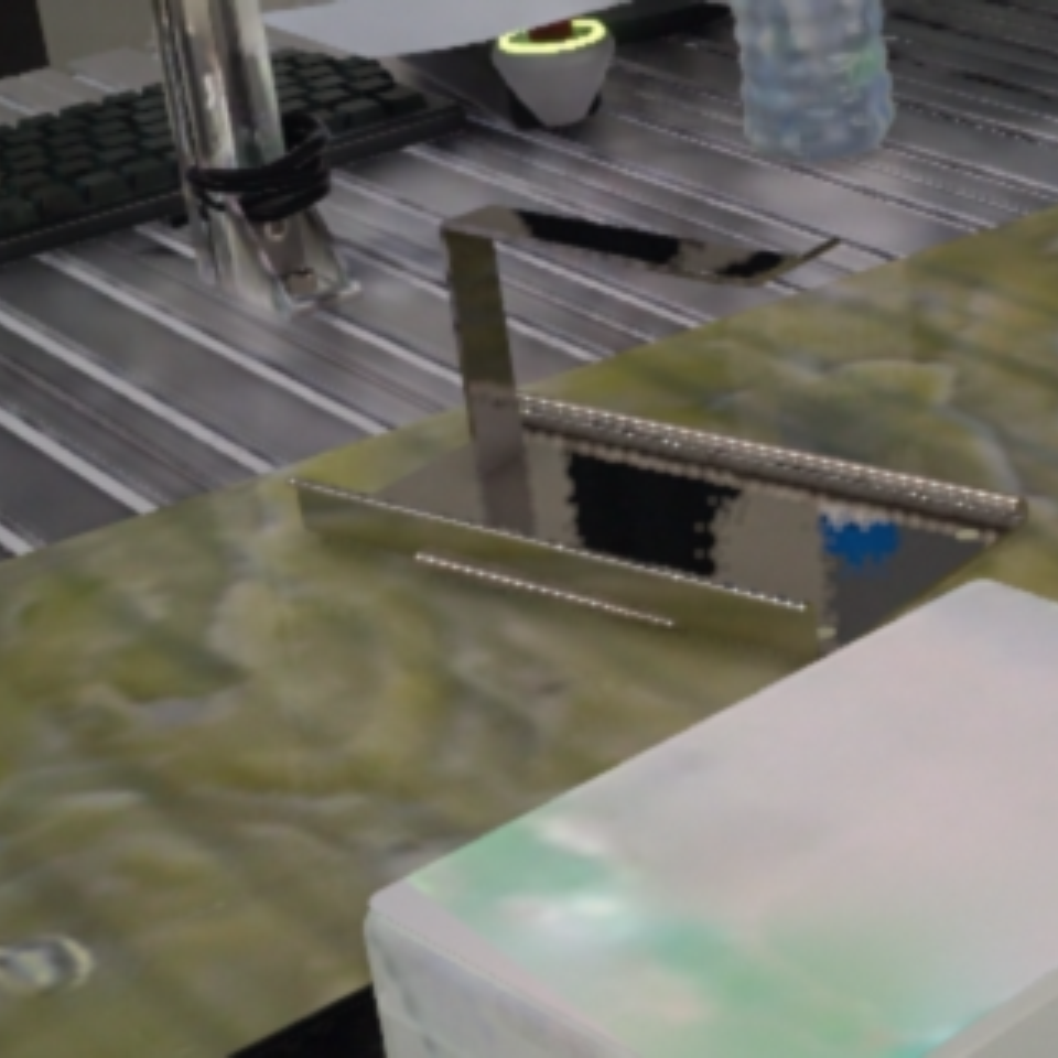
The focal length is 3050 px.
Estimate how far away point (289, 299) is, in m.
1.06
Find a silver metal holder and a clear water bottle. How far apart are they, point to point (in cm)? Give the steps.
Silver metal holder: pixel (593, 484), depth ≈ 89.1 cm
Clear water bottle: pixel (838, 51), depth ≈ 113.8 cm
Offset across the image ≈ 18.2 cm
Depth offset = 113.8 − 89.1 = 24.7 cm
Straight-line distance = √(offset across the image² + depth offset²) = √(18.2² + 24.7²) = 30.7 cm
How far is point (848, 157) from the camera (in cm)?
116.7
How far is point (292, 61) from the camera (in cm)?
130.6
